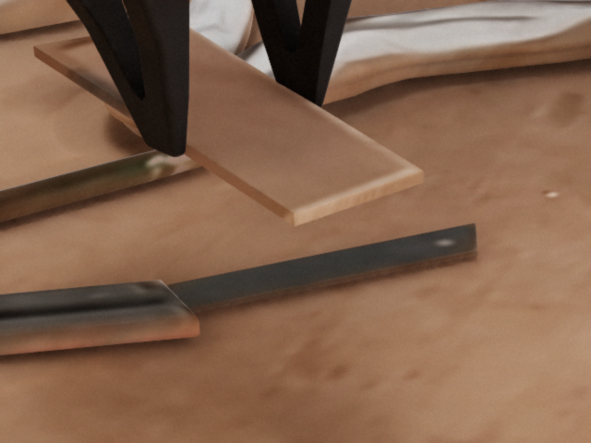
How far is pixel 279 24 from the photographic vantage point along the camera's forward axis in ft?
1.26

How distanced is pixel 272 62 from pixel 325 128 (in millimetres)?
33

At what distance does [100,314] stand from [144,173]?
9.0 cm

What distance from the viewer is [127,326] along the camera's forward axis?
40.3 cm

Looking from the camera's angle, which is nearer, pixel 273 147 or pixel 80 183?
pixel 273 147

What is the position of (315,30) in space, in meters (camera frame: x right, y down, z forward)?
(0.005, -0.047, 0.370)

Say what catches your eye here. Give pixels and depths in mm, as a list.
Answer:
- grey knife [174, 320]: 403 mm
- thin wooden board [248, 149]: 358 mm

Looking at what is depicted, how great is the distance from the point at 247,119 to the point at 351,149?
3.0cm

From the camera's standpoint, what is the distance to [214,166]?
35.3 centimetres

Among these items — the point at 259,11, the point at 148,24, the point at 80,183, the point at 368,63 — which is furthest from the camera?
the point at 368,63

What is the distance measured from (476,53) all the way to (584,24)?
0.144 ft

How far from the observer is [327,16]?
365 millimetres

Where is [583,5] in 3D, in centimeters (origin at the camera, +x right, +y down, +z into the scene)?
(10.9, -8.2, 56.8)

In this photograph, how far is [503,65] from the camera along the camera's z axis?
550mm

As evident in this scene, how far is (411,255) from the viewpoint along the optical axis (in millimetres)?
436

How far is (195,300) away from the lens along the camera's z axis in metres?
0.42

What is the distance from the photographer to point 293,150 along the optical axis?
0.36 meters

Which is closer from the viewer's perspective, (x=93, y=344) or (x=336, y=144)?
(x=336, y=144)
